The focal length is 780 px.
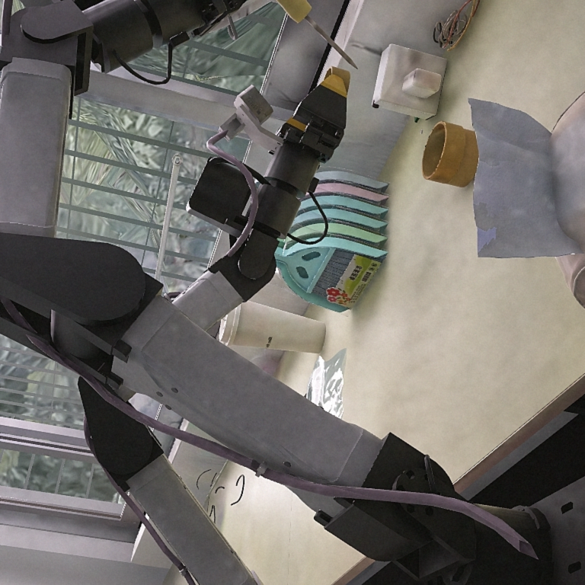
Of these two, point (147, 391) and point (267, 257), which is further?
point (267, 257)

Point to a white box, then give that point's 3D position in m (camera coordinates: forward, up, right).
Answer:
(407, 94), at (1.049, 0.266, 0.153)

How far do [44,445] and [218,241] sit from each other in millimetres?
1186

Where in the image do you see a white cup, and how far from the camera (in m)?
(311,337), 1.400 m

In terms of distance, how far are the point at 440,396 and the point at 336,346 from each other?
471 millimetres

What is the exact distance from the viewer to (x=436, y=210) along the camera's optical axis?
0.991 metres

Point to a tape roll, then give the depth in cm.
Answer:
[435,161], 93.8 cm

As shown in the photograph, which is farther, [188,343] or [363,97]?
[363,97]

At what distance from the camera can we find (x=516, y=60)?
33.19 inches

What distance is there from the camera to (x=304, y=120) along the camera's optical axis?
92.7cm

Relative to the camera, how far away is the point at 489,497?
2.234 metres

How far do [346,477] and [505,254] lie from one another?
0.184 m

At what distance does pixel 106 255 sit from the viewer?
55.4 centimetres

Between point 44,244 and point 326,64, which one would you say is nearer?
point 44,244

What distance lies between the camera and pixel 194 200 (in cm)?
92.7

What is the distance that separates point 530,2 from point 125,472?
67.4cm

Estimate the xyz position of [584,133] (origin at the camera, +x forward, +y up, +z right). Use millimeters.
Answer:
(545, 111, 203)

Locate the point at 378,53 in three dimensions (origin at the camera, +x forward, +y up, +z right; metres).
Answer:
(1.090, 0.332, 0.119)

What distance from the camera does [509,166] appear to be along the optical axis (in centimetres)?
54.1

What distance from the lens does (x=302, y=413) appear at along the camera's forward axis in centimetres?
55.8
